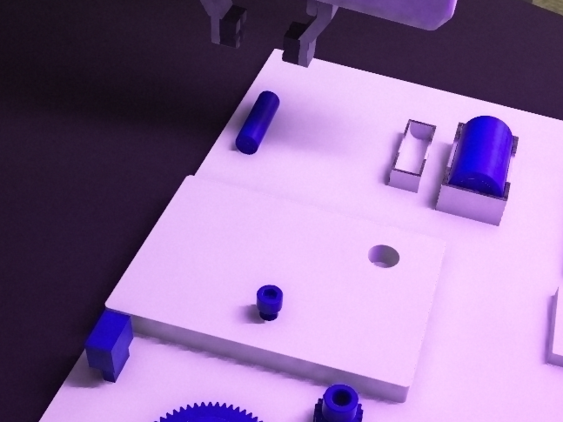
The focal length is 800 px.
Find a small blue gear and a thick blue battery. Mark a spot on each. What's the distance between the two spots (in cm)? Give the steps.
Small blue gear: at (343, 400), depth ≈ 36.3 cm
Thick blue battery: at (492, 140), depth ≈ 48.0 cm
Gap in the image plane ≈ 16.3 cm
Depth gap = 48.0 - 36.3 = 11.7 cm
Straight-line distance = √(gap in the image plane² + depth gap²) = √(16.3² + 11.7²) = 20.1 cm
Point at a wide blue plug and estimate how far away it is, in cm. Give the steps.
Location: (107, 356)
Edges: (97, 368), (125, 315)
Size in the image = √((125 - 97)² + (368 - 315)²) = 60 px
Physical size ≈ 2.7 cm
Depth = focal length × physical size / size in the image = 800 × 2.7 / 60 = 36.0 cm
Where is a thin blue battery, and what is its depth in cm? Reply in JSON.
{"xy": [253, 132], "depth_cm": 48.3}
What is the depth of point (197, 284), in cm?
39.6
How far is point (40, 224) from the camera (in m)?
0.435
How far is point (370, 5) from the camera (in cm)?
40.4
